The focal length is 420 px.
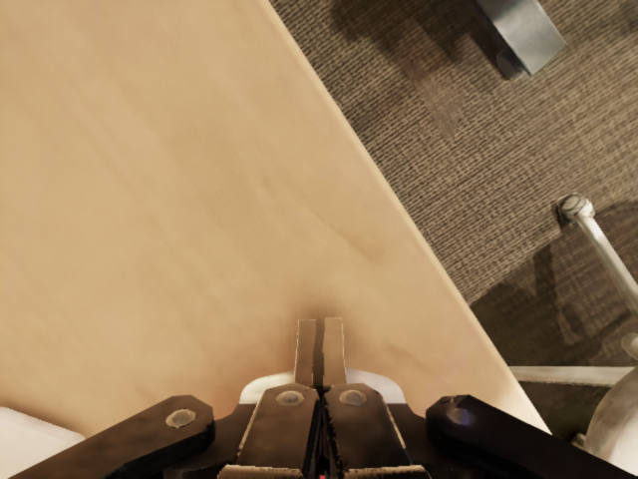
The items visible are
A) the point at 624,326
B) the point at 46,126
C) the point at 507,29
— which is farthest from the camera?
the point at 624,326

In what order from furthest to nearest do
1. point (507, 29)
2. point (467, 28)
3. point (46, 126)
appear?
point (467, 28)
point (507, 29)
point (46, 126)

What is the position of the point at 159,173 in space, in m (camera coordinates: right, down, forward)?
(-0.046, -0.019, 0.122)

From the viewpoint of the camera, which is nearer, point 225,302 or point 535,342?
point 225,302

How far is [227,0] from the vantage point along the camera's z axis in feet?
0.365

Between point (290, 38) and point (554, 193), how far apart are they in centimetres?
93.1

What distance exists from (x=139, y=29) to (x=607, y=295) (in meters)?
1.104

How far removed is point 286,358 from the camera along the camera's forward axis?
0.449ft

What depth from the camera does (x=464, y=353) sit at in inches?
5.37

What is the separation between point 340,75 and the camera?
2.745 ft

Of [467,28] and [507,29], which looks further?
[467,28]

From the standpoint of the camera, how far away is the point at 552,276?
941 mm

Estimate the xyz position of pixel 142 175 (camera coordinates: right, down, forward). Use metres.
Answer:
(-0.051, -0.019, 0.122)

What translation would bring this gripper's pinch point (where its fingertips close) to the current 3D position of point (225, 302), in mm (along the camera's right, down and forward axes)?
(-30, -13, 5)

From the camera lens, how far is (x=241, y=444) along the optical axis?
69 millimetres

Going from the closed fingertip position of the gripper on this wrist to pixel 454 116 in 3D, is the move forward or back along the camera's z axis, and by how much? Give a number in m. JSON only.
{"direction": "forward", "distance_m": 0.729}

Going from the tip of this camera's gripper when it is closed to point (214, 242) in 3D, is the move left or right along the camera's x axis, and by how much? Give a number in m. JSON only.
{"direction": "left", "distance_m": 0.032}

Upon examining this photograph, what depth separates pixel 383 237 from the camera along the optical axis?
127 millimetres

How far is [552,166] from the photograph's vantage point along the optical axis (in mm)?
881

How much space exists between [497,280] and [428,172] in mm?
294

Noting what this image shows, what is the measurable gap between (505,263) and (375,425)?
0.949 m

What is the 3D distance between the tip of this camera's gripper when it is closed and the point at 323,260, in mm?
26

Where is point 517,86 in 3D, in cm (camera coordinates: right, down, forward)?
(39.4, -30.3, 84.2)

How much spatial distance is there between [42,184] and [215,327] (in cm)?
6.6

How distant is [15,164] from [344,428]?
117 millimetres

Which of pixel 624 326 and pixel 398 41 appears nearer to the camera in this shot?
pixel 398 41

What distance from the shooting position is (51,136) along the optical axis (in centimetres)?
12.0
